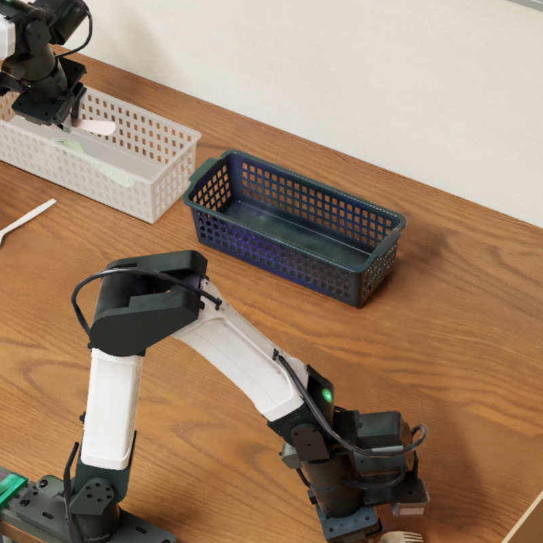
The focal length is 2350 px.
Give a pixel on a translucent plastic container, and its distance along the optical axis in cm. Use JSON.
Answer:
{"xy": [19, 147], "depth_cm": 335.0}

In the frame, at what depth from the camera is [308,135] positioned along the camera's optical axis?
3.41 meters

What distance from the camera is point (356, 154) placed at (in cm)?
337.6

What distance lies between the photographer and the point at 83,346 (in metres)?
3.12

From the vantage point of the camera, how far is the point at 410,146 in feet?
10.83

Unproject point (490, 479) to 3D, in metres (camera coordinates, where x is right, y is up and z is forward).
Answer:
(0.273, -0.258, 2.928)

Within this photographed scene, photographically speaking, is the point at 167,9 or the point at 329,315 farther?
the point at 167,9

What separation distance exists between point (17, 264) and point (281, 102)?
45.9 cm

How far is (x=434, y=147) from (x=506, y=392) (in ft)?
1.36

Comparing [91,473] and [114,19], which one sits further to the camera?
[114,19]

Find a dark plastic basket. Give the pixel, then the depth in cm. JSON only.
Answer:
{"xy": [270, 225], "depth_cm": 327.7}

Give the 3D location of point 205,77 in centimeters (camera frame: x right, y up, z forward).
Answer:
(-9.7, 28.5, 345.4)

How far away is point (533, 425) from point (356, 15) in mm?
622

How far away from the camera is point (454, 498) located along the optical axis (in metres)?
2.91

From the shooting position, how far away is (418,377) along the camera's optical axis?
3059 mm

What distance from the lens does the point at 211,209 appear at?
3181mm

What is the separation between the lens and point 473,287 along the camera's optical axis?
3177mm

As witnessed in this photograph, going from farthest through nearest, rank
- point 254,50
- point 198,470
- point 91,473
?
point 254,50 > point 198,470 > point 91,473

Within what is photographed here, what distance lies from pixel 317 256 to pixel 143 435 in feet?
1.10
